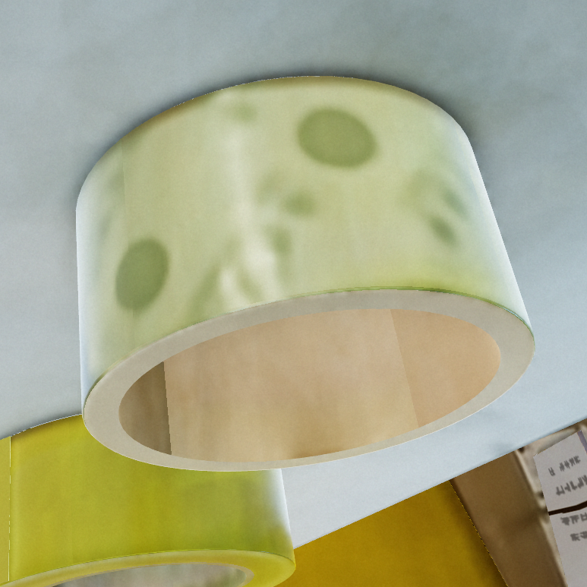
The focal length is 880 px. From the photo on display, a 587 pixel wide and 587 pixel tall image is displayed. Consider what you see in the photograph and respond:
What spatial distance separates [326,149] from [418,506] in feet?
2.418

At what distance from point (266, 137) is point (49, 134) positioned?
0.043 m

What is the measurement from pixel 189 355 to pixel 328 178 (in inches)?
3.13

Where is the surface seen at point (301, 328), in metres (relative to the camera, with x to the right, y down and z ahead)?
(0.002, 0.009, 0.227)

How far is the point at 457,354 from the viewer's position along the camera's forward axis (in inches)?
7.83

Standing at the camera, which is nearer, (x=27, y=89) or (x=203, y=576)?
(x=27, y=89)

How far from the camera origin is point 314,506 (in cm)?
43.8

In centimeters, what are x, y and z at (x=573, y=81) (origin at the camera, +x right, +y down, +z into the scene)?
(5.6, -4.2, 17.6)

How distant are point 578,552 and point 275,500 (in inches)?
20.92

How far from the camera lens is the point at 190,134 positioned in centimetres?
15.7

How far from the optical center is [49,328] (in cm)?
23.3

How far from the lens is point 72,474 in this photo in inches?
10.97

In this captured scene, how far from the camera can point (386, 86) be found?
0.166 meters

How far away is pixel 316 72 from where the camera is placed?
161 millimetres

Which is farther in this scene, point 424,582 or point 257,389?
point 424,582

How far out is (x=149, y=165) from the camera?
0.160m

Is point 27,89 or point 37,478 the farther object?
point 37,478

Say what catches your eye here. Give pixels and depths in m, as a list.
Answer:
- pale green tape roll (235,247): 0.144 m
- yellow tape roll (102,517): 0.272 m
